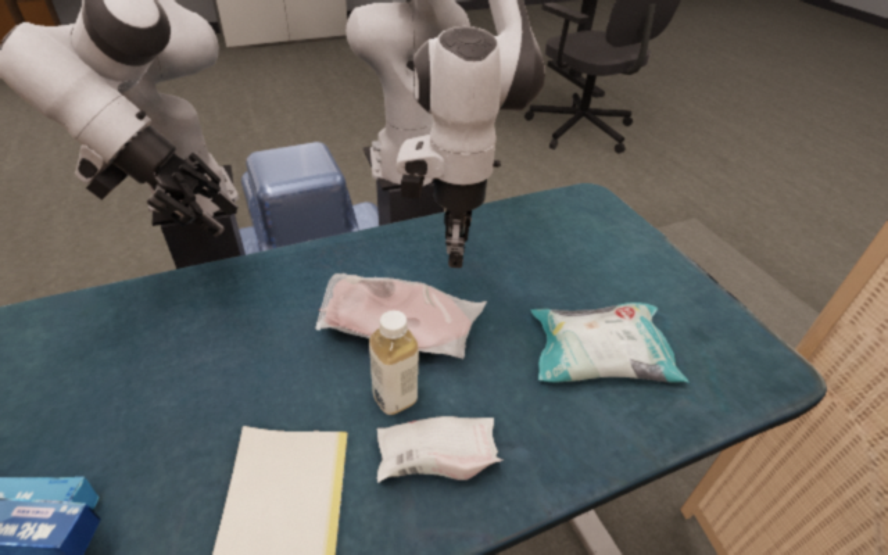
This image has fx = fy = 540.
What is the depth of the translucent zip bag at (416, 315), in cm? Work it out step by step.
Physical size ≈ 24.1 cm
Edge pixels: (324, 297), (470, 327)
Size in pixels = sqrt((470 - 324)^2 + (327 - 297)^2) = 149 px
Distance = focal length * physical size / size in pixels = 540 * 24.1 / 149 = 87.3 cm
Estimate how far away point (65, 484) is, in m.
0.665
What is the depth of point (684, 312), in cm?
100.9
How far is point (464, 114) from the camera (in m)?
0.655
